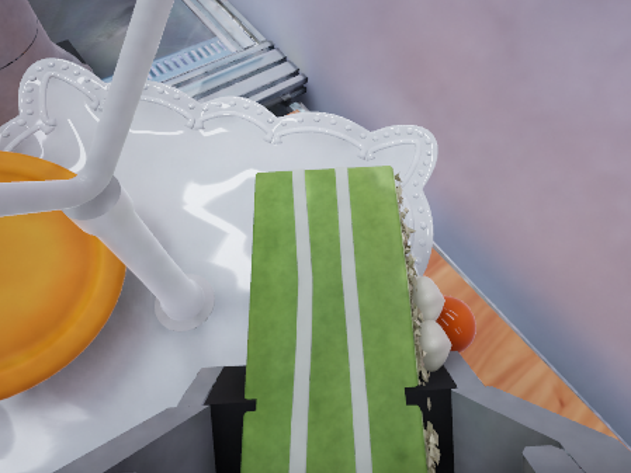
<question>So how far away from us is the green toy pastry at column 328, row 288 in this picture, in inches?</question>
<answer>approximately 3.1 in</answer>
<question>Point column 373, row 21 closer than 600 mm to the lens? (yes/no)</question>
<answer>yes</answer>
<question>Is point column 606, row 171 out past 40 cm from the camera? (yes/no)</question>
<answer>no</answer>
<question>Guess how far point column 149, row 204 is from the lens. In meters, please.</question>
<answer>approximately 0.137 m</answer>
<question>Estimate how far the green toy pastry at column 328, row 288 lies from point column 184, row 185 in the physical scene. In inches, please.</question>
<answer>approximately 3.3 in</answer>
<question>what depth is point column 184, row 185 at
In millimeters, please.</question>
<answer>approximately 140 mm</answer>
